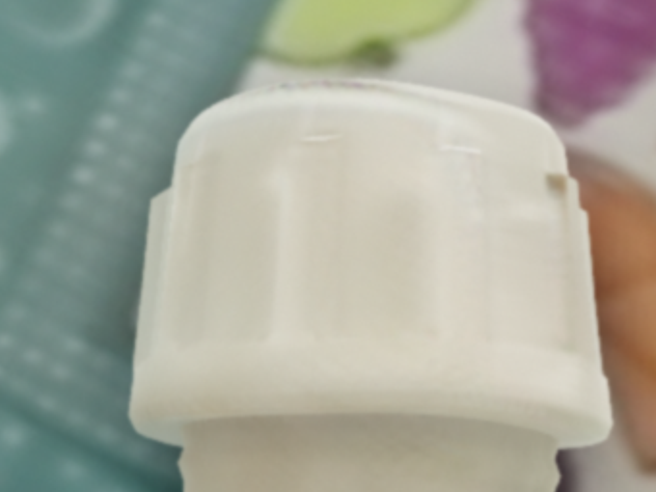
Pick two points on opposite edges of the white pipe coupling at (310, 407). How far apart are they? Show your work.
True size ≈ 3.8 cm
Edges: (129, 407), (609, 407)
Size in the image = 609 - 129 = 480 px
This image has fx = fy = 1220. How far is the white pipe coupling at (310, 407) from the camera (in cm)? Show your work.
Distance from the camera = focal length · true size / size in the image = 1220 · 3.8 / 480 = 9.7 cm
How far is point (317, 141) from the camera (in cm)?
9.4
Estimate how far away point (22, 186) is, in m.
0.134
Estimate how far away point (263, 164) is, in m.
0.096
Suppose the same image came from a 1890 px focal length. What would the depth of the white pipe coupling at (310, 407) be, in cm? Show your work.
Distance from the camera = focal length · true size / size in the image = 1890 · 3.8 / 480 = 15.0 cm
